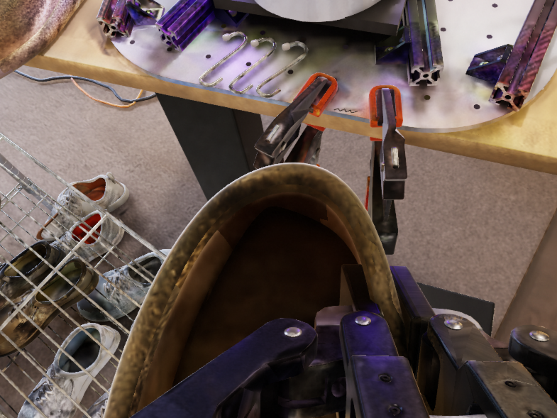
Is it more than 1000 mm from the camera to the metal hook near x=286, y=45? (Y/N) N
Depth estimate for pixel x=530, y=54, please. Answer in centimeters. 38.8
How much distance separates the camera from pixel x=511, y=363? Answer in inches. 3.9
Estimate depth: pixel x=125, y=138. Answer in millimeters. 1422
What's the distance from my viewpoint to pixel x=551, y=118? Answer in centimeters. 38.5
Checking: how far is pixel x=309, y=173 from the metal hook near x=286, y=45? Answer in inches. 12.9
